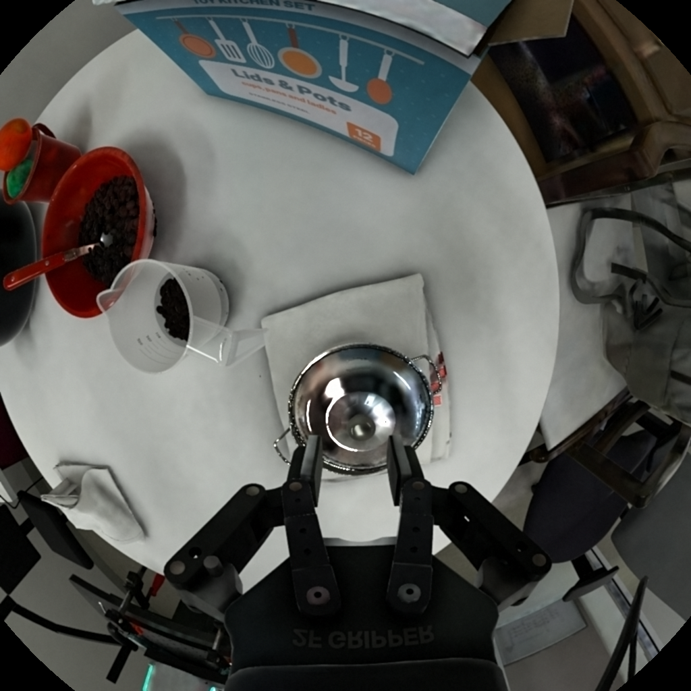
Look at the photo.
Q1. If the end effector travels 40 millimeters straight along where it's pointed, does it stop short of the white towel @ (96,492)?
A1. yes

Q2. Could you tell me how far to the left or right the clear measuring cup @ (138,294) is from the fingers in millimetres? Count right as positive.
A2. -178

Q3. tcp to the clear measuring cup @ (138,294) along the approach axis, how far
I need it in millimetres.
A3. 70

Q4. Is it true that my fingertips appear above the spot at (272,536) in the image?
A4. yes

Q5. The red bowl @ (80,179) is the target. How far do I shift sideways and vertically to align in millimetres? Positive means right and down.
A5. [-275, -210]

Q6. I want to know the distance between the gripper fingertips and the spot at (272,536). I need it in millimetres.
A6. 269

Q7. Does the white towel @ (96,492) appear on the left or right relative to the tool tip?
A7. left

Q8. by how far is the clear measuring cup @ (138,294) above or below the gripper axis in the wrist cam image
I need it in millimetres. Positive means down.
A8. -84

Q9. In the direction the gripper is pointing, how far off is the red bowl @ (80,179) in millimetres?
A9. 87

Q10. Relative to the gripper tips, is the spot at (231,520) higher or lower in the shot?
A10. lower

